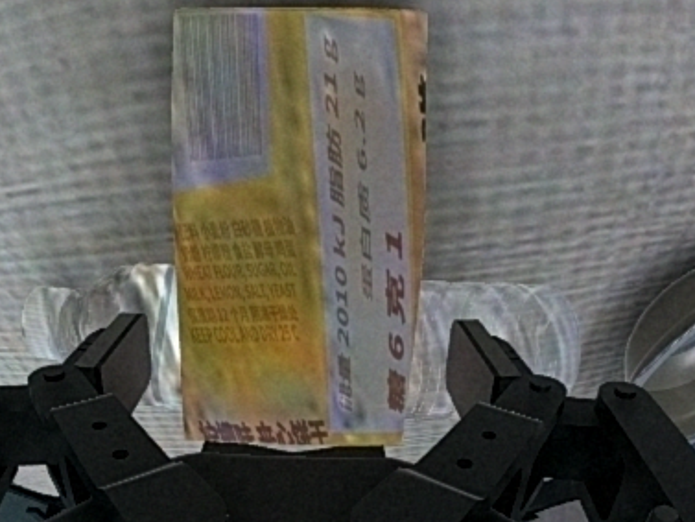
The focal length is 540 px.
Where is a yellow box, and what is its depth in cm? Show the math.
Location: (310, 259)
Edges: (173, 225), (423, 227)
Size in the image = √((423 - 173)² + (227 - 225)²) = 250 px
Real size ≈ 7.1 cm
Distance = focal length · real size / size in the image = 540 · 7.1 / 250 = 15.3 cm
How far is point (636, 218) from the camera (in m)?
0.20
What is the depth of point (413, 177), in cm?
14.5
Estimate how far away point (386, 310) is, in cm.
15.1
